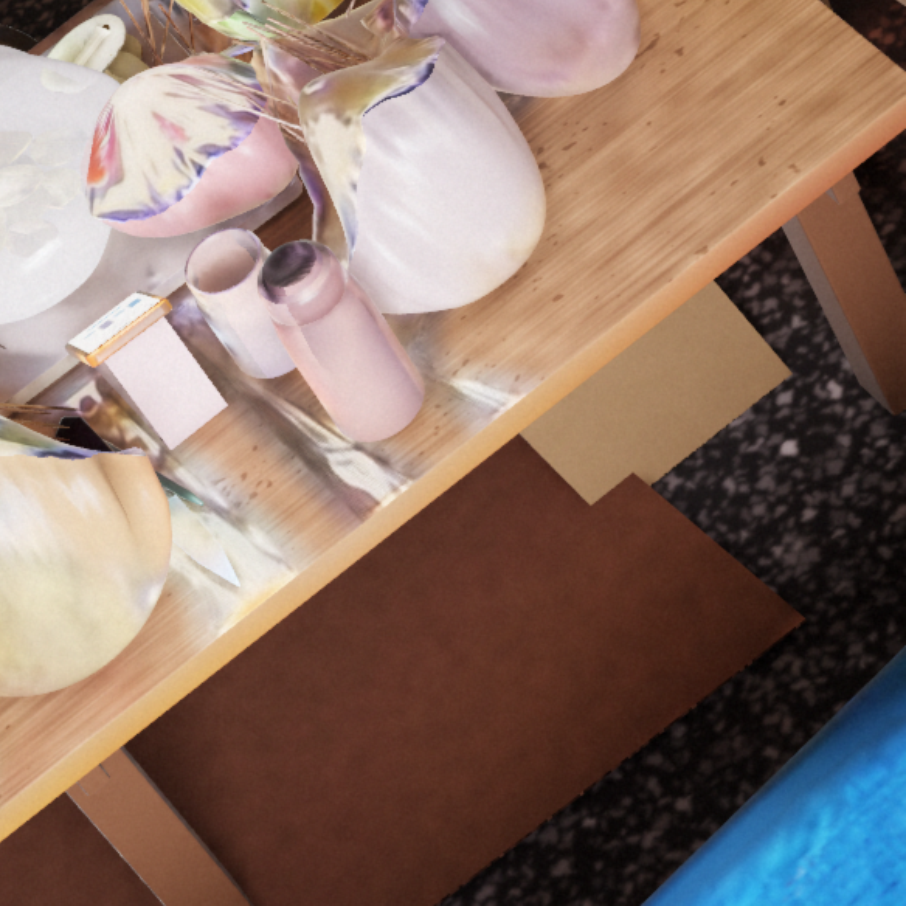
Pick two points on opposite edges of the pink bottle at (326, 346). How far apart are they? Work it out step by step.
Physical size ~ 7.4 cm
Opposite edges: (296, 367), (379, 312)
Apparent size = sqrt((379 - 296)**2 + (367 - 312)**2) = 100 px
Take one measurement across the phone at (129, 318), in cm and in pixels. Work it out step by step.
Physical size ~ 8.0 cm
Opposite edges: (77, 358), (159, 296)
Apparent size = sqrt((159 - 77)**2 + (358 - 296)**2) = 103 px
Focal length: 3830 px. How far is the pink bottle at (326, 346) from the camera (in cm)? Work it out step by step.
Distance from the camera = focal length * physical size / apparent size = 3830 * 7.4 / 100 = 283.4 cm
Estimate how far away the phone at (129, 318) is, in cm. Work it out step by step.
Distance from the camera = focal length * physical size / apparent size = 3830 * 8.0 / 103 = 297.5 cm
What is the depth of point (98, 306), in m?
3.048
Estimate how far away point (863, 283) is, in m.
3.105
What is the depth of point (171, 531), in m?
2.809
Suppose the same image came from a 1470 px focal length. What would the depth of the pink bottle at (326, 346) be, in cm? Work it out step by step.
Distance from the camera = focal length * physical size / apparent size = 1470 * 7.4 / 100 = 108.8 cm
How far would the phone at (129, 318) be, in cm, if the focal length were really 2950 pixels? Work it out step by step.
Distance from the camera = focal length * physical size / apparent size = 2950 * 8.0 / 103 = 229.1 cm
